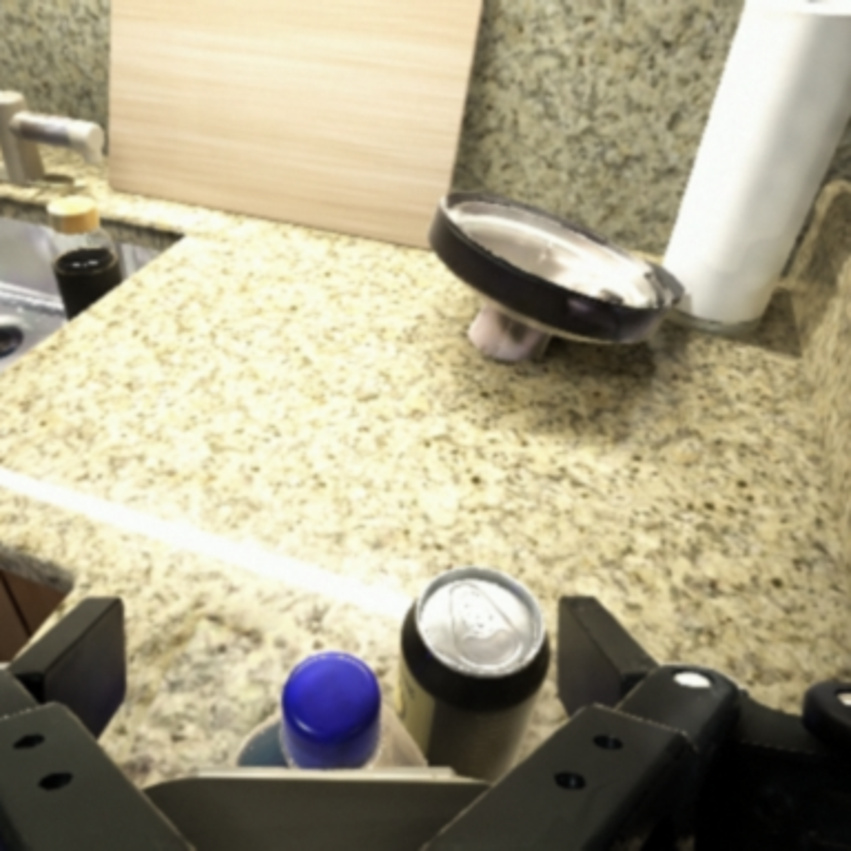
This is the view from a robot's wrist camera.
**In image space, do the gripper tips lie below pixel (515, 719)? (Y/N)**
N

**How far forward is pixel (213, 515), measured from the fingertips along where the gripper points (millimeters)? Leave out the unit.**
350

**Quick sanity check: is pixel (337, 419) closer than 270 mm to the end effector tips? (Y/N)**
N

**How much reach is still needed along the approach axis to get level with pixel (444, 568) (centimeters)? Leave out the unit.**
31.6

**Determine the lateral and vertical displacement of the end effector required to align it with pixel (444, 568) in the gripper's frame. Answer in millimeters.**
right by 55, down by 80

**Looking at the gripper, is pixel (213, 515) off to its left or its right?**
left

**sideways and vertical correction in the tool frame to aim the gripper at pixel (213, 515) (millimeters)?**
left by 107, down by 50

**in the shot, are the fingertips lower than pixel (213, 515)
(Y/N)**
Y

